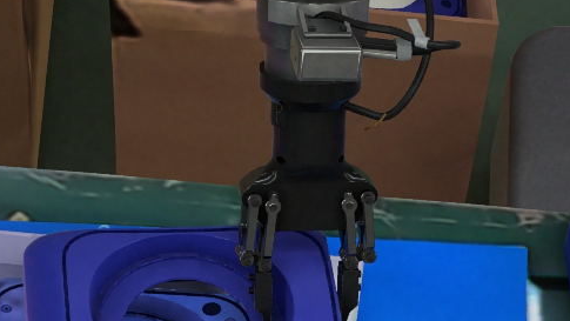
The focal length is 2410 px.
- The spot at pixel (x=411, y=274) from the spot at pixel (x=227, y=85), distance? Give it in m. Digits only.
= 0.58
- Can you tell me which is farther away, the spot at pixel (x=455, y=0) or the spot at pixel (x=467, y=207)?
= spot at pixel (x=455, y=0)
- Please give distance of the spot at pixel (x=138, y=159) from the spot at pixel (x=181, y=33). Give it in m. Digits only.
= 0.22
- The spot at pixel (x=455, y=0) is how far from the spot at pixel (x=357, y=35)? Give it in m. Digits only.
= 0.85
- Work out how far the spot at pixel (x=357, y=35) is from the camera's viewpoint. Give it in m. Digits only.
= 1.58
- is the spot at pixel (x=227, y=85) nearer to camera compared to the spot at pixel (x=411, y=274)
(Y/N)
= N.
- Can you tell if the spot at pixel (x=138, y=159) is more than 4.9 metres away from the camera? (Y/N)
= N.
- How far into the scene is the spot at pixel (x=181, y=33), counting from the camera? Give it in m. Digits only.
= 2.33
